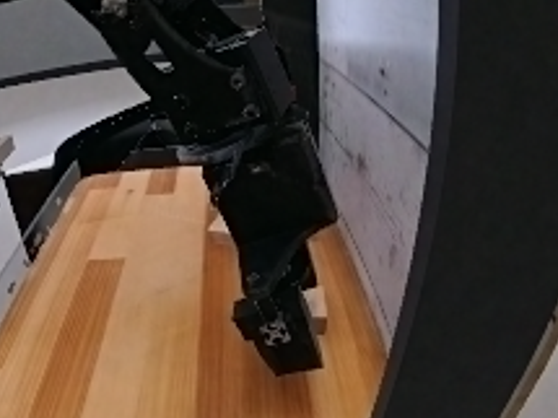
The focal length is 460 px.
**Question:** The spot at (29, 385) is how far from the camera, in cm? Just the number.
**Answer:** 21.9

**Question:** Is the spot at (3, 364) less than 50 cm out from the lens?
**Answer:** Yes

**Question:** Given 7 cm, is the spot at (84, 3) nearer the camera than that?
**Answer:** No

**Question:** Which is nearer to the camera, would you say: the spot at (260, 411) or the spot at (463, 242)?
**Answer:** spot at (463, 242)

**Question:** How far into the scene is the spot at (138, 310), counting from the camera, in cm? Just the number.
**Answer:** 28.3

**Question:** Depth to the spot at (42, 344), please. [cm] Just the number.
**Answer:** 25.0

